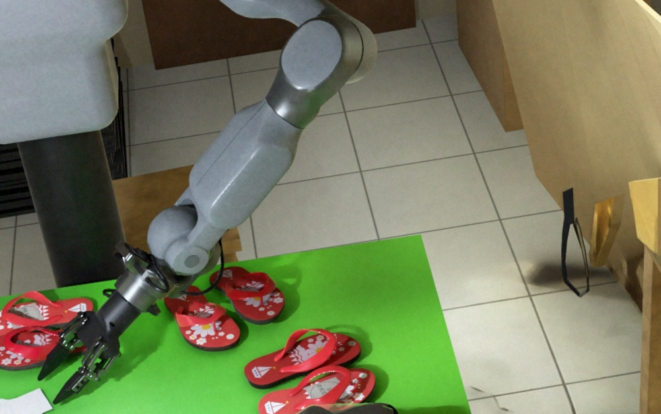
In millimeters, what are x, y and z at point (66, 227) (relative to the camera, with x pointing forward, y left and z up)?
(2287, 418, -32)

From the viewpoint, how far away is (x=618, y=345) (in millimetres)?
3148

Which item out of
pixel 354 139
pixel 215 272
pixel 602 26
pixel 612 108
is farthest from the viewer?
pixel 354 139

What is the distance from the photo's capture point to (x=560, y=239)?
11.385 feet

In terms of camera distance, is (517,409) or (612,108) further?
(517,409)

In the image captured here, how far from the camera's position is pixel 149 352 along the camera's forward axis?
2157 mm

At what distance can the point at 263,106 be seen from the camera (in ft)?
6.46

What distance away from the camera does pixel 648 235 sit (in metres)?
2.37

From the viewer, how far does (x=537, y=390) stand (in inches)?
120.48

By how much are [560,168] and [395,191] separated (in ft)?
1.58

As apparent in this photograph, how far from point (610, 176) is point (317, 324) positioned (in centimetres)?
106.5

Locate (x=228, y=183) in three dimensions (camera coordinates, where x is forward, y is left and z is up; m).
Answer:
(1.973, 0.139, 0.032)

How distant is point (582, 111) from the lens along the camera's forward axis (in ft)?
9.78

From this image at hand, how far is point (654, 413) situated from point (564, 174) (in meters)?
0.81

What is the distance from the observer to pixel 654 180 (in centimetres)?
228.6

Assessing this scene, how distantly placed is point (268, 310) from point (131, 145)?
1919mm
